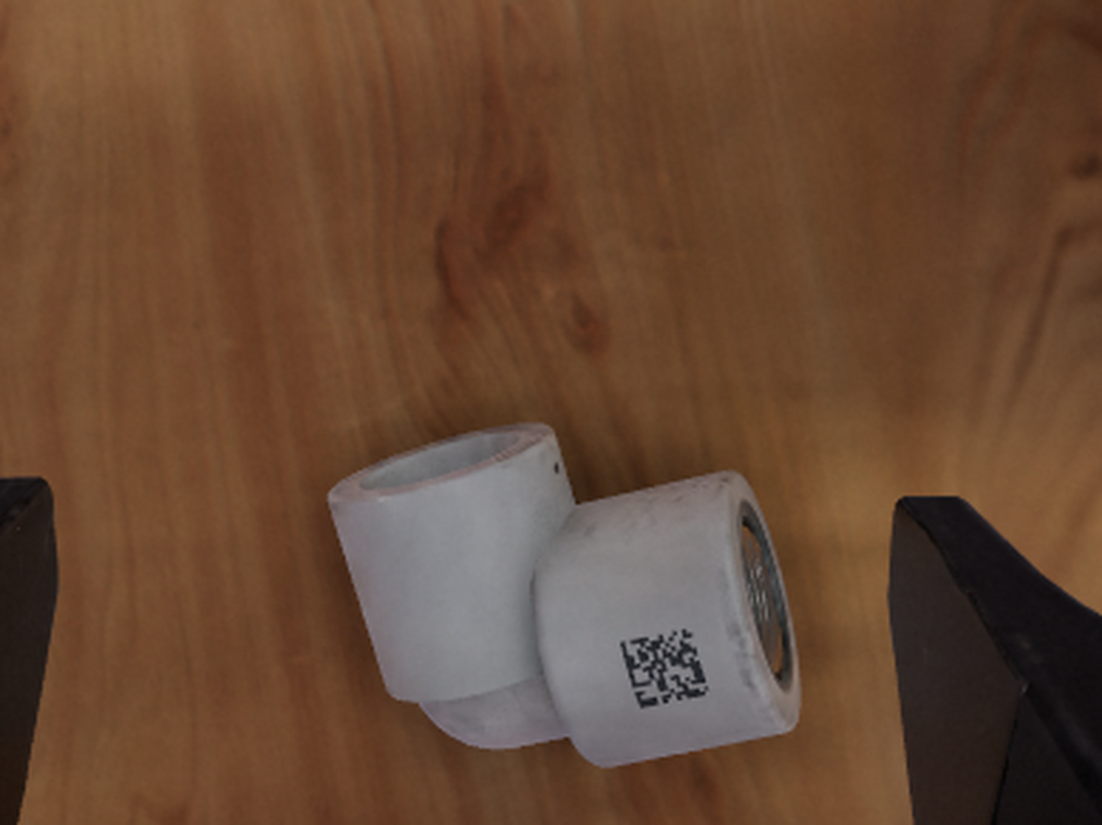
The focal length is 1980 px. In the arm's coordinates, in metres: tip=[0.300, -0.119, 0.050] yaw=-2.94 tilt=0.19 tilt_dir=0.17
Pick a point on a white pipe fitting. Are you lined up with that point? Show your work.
White pipe fitting: at (483, 605)
Going straight down, the gripper lands at: (621, 374)
Gap right in the picture ≈ -0.013 m
Gap up in the picture ≈ -0.024 m
Picture right, in the arm's axes = (cos(yaw), sin(yaw)) = (cos(-2.94), sin(-2.94)) = (-0.980, -0.200)
Picture up, in the arm's axes = (-sin(yaw), cos(yaw)) = (0.200, -0.980)
Move = gap right × picture right + gap up × picture up = -0.013 × (-0.980, -0.200) + (-0.024) × (0.200, -0.980) = (0.008, 0.026) m
Target = tip + move = (0.300, -0.119) + (0.008, 0.026) = (0.308, -0.093) m
Distance to move = √(0.008² + 0.026²) = 0.027 m
Lined up (within 0.02 m)? 0.027 ≥ 0.02, so no
